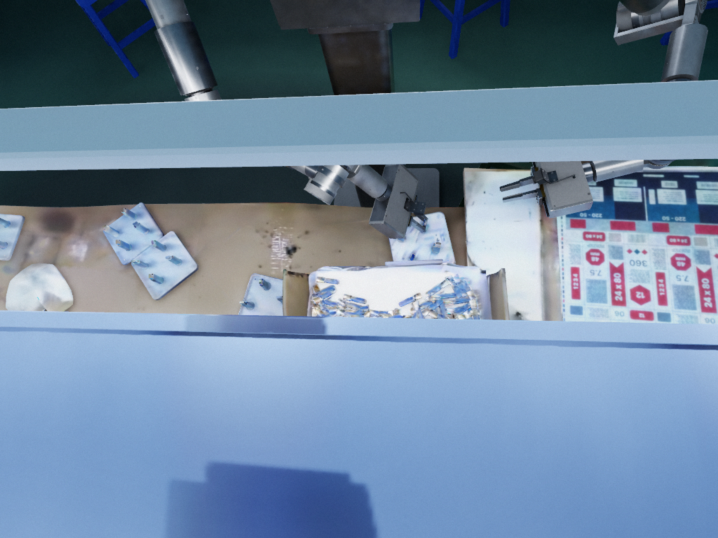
How much is the distance from the large open brown cardboard box at pixel [300, 291] to the pale blue square plate at pixel [154, 266]?
Answer: 51.3 cm.
Estimate, in the real 3D scene, the distance from the surface at [714, 310] to the surface at [266, 200].
Answer: 170.9 cm.
how far is the surface at [653, 134] from the surface at [504, 272] in real life
Answer: 45.8 cm.
